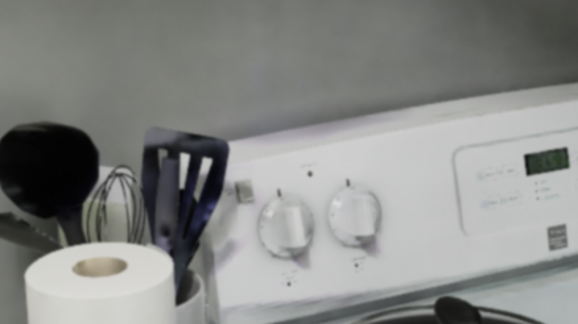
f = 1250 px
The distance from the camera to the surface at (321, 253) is 117.5 cm.
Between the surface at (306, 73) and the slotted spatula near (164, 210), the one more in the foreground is the slotted spatula near (164, 210).
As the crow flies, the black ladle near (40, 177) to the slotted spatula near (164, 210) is 11.0 cm.
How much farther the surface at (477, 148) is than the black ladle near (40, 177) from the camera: 21.1 cm.
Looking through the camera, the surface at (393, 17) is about 127.4 cm away.
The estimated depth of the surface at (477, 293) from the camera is 129.8 cm.
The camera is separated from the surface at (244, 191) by 114.1 cm.
